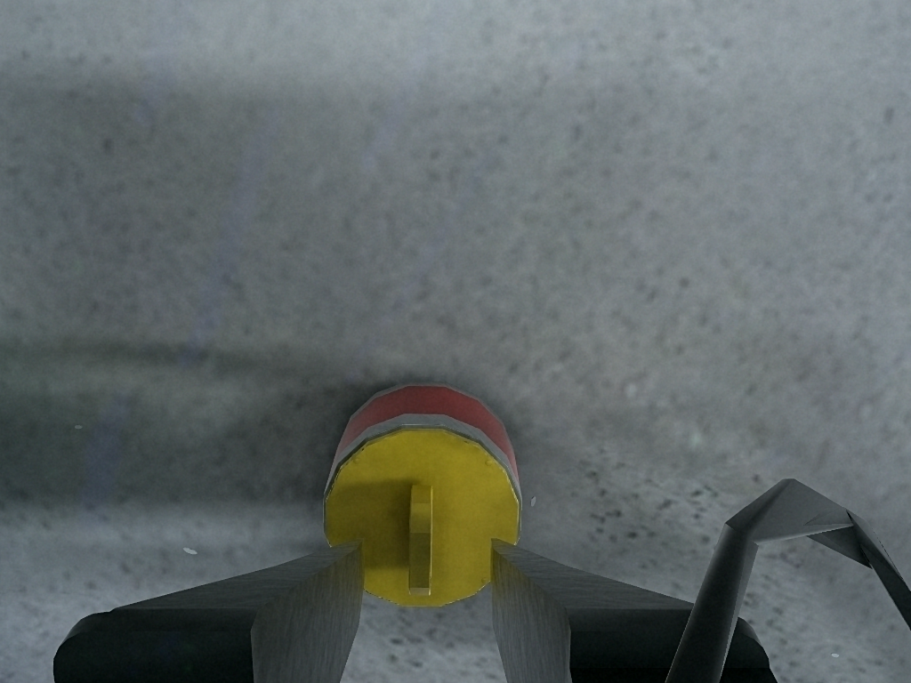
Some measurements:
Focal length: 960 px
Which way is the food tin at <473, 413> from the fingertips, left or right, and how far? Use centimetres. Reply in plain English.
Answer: The horizontal offset in the image from the tool tip to the food tin at <473, 413> is 1.1 centimetres to the right.
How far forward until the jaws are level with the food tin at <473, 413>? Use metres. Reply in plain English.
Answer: The forward offset of the food tin at <473, 413> from the gripper's fingertips along the gripper's pointing direction is 0.040 metres.
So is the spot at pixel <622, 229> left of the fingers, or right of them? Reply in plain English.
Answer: Relative to my fingers, the spot at pixel <622, 229> is on my right.
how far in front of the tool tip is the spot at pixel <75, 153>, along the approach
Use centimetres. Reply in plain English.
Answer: The approach depth from the fingertips to the spot at pixel <75, 153> is about 5.8 centimetres.
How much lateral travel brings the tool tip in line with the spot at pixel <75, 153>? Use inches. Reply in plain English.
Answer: The TCP must translate sideways to align with the spot at pixel <75, 153>, by 3.7 inches to the left.
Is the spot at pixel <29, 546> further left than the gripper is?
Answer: yes
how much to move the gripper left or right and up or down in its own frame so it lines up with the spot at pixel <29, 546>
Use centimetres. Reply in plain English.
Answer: The alignment correction needed for the spot at pixel <29, 546> in the tool frame is 11.9 centimetres to the left and 3.0 centimetres down.
